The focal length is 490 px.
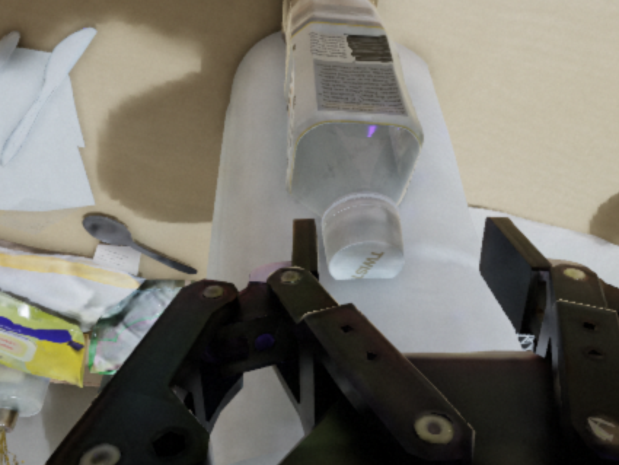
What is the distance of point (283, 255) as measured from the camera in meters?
0.212

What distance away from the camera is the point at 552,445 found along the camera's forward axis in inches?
3.04

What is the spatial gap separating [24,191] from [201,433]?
1.452ft

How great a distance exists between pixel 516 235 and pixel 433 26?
0.246 meters

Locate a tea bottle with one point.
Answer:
[325,86]

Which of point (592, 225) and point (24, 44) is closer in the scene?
point (24, 44)

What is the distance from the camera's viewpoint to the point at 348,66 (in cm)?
23.3

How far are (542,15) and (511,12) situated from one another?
0.075 feet

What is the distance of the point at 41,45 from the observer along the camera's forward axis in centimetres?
34.4

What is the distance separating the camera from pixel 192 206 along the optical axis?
470 millimetres

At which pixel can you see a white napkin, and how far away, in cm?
[64,182], 43.8 cm

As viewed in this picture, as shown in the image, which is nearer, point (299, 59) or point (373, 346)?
point (373, 346)

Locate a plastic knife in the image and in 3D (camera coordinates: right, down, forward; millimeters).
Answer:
(70, 44), at (-165, -130, 339)

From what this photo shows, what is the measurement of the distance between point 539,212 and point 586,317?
0.439m

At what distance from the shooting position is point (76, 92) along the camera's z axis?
373 mm

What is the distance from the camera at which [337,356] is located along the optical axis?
0.088 meters

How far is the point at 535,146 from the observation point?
431 mm

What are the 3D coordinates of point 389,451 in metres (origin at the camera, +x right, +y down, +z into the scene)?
(0.012, 0.033, 0.074)

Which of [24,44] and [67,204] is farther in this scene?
[67,204]

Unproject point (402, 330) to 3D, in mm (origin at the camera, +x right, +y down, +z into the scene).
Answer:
(34, 36, 181)
